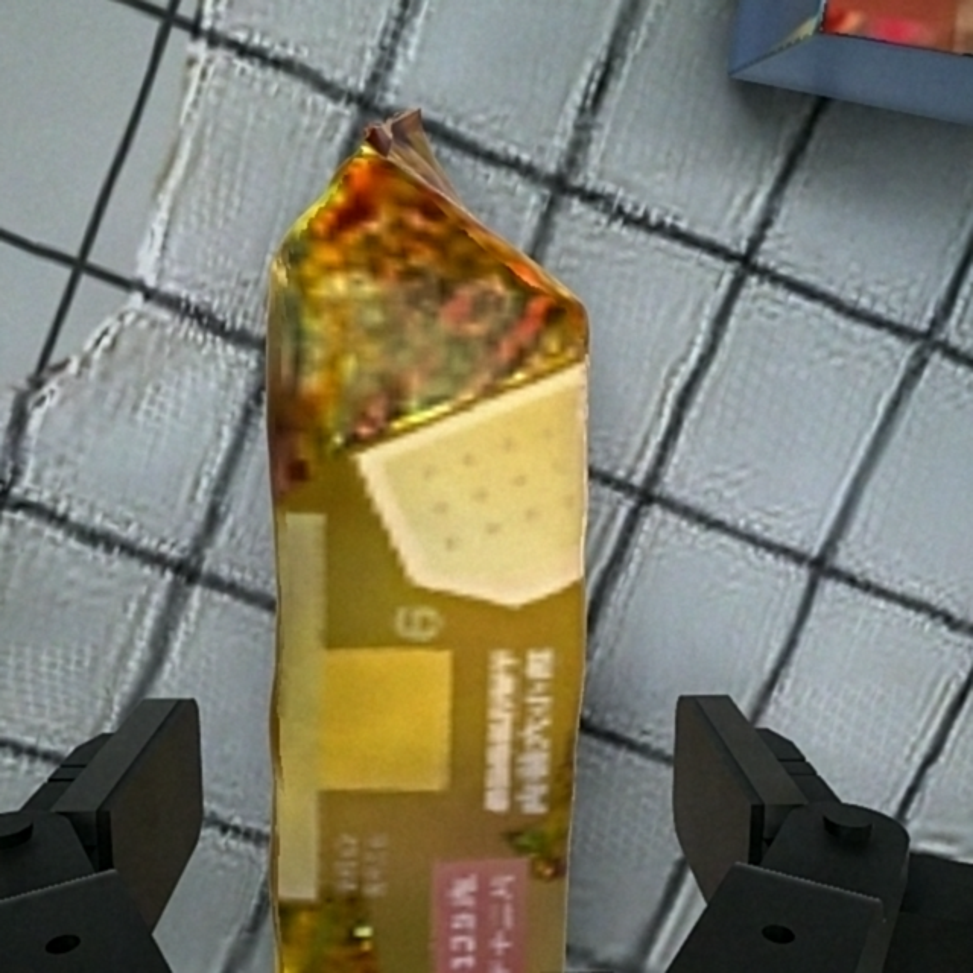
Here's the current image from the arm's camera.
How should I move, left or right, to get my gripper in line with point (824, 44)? right
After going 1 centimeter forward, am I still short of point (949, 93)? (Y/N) Y
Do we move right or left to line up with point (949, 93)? right
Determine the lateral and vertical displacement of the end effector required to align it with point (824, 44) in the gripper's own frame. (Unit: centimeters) 5.6 right / 10.3 up
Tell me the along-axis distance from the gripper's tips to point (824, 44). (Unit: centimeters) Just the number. 1.2
